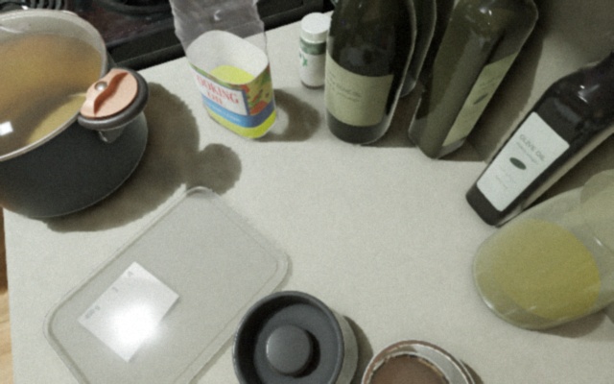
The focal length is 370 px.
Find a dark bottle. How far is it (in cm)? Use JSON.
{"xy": [381, 26], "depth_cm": 35.7}
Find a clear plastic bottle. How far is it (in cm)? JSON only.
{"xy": [219, 25], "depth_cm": 36.5}
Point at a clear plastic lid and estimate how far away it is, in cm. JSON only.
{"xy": [112, 310], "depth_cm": 41.5}
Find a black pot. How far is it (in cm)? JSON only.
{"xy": [110, 120], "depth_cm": 36.4}
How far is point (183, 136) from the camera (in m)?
0.532
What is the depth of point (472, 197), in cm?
45.8
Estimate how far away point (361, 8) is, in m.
0.354
